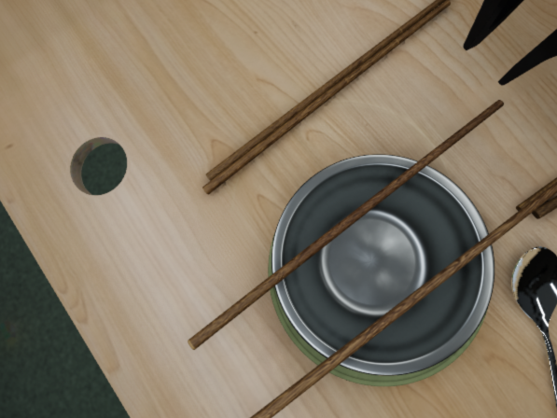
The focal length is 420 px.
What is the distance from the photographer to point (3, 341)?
101.7 cm

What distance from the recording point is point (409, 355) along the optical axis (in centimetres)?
25.9

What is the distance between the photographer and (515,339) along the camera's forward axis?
0.300 m

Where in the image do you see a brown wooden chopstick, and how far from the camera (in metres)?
(405, 306), 0.254 metres

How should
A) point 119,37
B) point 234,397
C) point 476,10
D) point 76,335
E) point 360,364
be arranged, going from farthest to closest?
1. point 76,335
2. point 119,37
3. point 476,10
4. point 234,397
5. point 360,364

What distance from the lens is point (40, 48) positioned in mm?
376

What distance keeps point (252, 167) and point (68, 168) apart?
158 millimetres

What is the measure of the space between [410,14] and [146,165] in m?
0.253

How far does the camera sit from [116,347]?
329mm

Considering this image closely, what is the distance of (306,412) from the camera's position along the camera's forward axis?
30.8 centimetres

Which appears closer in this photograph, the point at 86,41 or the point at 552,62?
the point at 552,62

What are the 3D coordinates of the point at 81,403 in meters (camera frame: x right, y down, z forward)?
(-0.450, 0.443, 0.976)

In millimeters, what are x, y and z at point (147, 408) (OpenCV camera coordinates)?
(-98, 149, 320)

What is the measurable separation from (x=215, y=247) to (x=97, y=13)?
24.2 centimetres

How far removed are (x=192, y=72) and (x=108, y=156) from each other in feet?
2.581

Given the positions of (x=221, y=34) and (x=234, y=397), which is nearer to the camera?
(x=234, y=397)

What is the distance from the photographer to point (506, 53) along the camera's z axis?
1.081 feet

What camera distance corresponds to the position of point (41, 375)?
99.5cm

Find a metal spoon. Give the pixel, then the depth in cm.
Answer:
(535, 294), 30.0 cm
